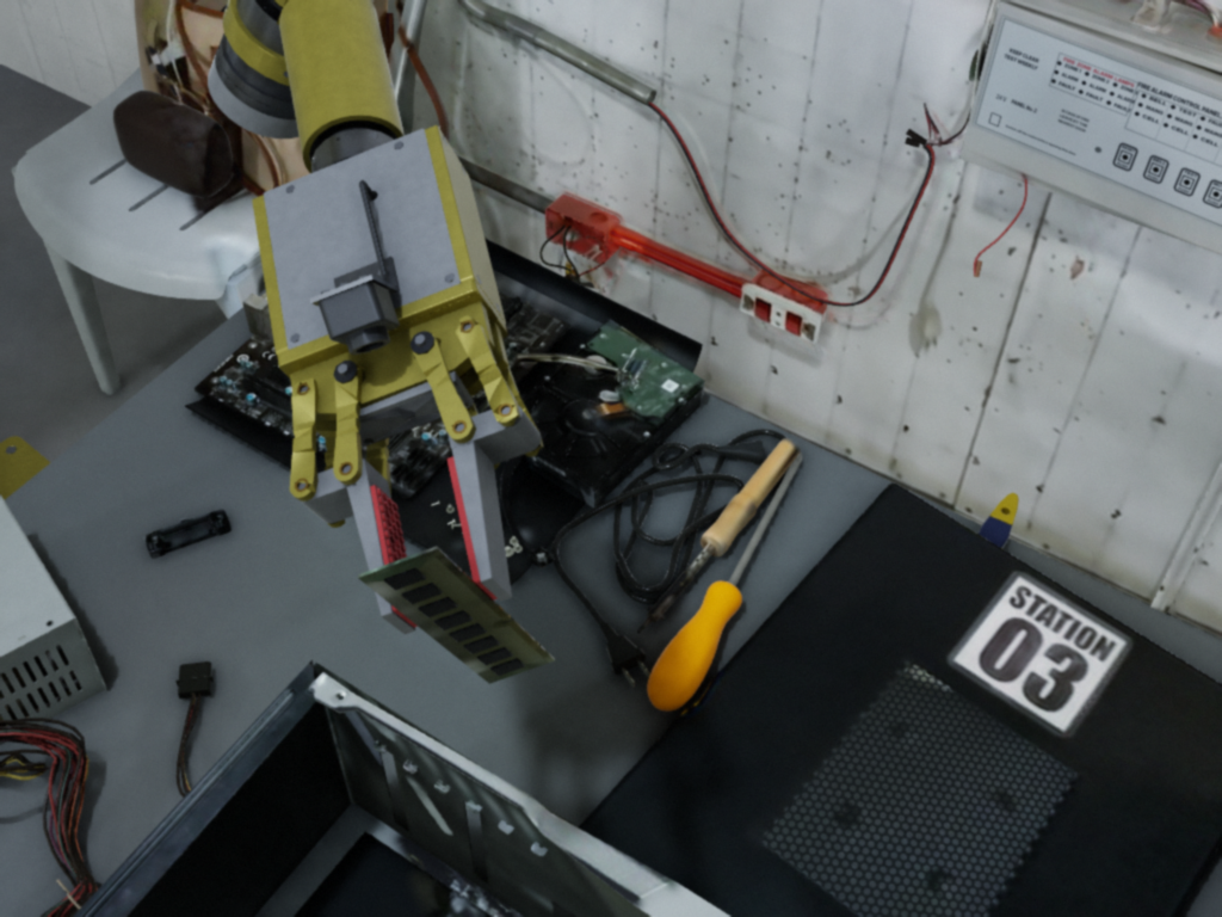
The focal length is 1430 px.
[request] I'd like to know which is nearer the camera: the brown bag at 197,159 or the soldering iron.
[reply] The soldering iron.
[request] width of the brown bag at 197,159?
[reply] Approximately 104 millimeters.
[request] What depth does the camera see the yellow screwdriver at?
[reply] Approximately 955 millimeters.
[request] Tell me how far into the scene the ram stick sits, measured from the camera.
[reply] Approximately 588 millimeters.
